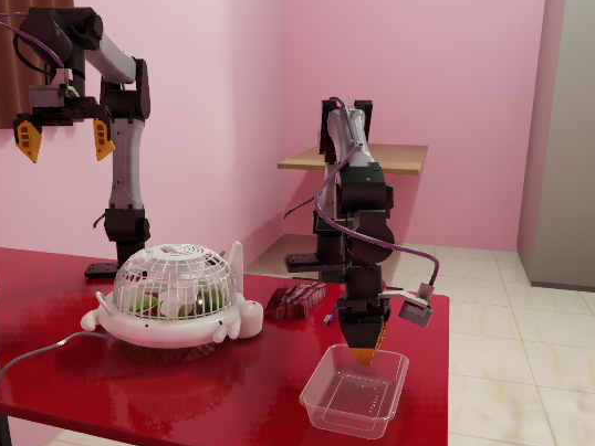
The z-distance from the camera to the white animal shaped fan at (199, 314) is 0.858 meters.
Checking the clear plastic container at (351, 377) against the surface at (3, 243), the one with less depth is the clear plastic container at (351, 377).
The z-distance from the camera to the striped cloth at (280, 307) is 0.976 meters.
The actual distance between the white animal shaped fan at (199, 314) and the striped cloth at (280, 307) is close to 0.174 meters.
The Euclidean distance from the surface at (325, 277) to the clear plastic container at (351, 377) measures 0.505 meters.
